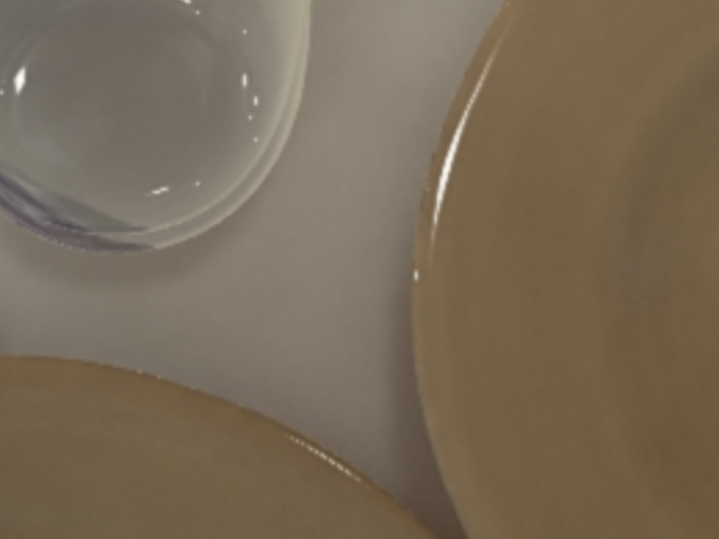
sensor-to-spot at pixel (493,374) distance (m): 0.306
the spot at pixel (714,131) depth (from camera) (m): 0.338
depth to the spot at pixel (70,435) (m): 0.298
